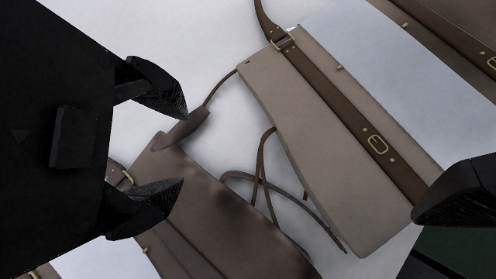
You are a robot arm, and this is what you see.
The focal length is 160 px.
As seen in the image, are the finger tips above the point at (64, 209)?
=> yes
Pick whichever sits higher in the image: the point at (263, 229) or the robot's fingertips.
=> the robot's fingertips
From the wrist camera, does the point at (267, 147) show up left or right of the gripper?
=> right
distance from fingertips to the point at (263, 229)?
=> 6.6 inches
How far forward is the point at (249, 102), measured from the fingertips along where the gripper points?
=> 4.2 inches
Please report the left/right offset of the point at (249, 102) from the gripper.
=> 2.9 inches to the right
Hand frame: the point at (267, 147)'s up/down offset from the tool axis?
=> 0.2 inches up
